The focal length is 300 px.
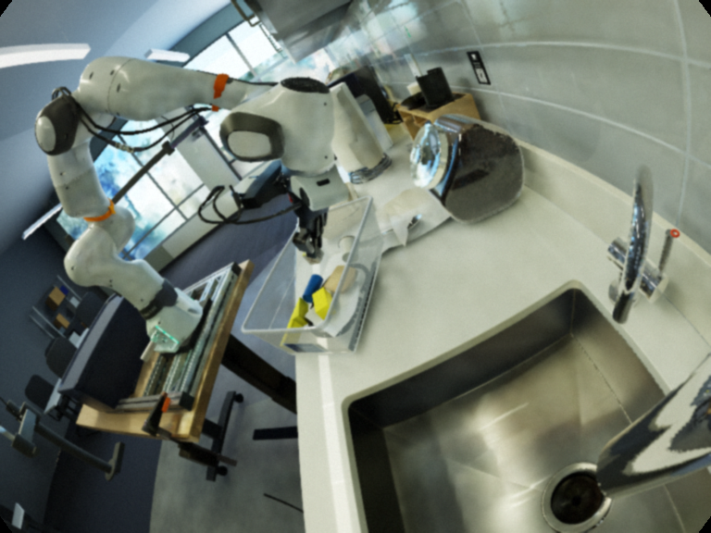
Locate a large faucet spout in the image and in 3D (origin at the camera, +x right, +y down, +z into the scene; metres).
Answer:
(630, 448), at (0.095, 0.063, 0.057)

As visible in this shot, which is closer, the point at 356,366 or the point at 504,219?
the point at 356,366

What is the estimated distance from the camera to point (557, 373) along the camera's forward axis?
42.5 cm

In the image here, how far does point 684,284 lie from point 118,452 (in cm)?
128.8

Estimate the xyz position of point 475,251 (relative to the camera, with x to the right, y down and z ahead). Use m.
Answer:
(0.218, -0.028, 0.515)

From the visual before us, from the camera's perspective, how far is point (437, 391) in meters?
0.474

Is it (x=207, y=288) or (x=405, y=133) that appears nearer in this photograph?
(x=207, y=288)

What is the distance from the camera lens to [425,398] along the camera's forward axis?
0.481m

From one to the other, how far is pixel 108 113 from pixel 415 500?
0.840m

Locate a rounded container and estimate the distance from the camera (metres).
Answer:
(467, 192), 0.504 metres

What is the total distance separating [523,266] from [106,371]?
46.22 inches

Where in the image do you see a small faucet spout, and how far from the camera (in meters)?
[642, 223], 0.141 meters

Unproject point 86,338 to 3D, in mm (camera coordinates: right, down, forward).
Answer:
(-1163, 310, 899)

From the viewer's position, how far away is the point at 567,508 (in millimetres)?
273

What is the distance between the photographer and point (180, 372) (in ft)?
2.199

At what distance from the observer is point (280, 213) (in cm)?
45.0

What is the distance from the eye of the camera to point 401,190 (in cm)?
81.6

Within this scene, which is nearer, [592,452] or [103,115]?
[592,452]

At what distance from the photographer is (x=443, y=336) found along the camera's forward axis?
16.85 inches

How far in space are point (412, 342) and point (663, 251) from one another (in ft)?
1.215
